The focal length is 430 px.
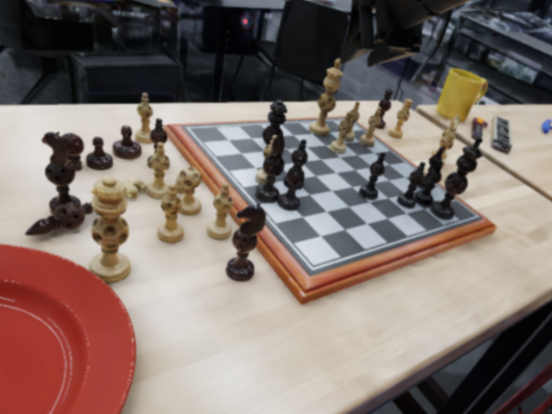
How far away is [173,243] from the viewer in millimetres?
483

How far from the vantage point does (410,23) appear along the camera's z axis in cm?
55.0

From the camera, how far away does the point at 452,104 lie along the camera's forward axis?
100.4 centimetres

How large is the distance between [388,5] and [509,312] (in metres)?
0.414

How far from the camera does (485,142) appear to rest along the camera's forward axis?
956mm

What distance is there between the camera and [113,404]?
0.301 m

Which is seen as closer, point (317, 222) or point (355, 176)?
point (317, 222)

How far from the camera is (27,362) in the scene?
339mm

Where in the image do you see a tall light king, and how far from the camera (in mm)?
[333,75], 694 mm

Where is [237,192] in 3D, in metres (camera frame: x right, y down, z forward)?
(-0.044, -0.015, 0.553)

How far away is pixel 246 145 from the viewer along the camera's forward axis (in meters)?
0.660

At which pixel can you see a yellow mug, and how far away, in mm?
(454, 89), 990 mm

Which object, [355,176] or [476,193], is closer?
[355,176]

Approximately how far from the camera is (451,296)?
49.2 centimetres

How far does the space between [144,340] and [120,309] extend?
0.034m

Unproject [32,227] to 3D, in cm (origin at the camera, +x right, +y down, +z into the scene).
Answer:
(-23.0, 2.2, 44.3)

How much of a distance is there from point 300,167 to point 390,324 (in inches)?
8.35

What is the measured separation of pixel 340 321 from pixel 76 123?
47.2 centimetres
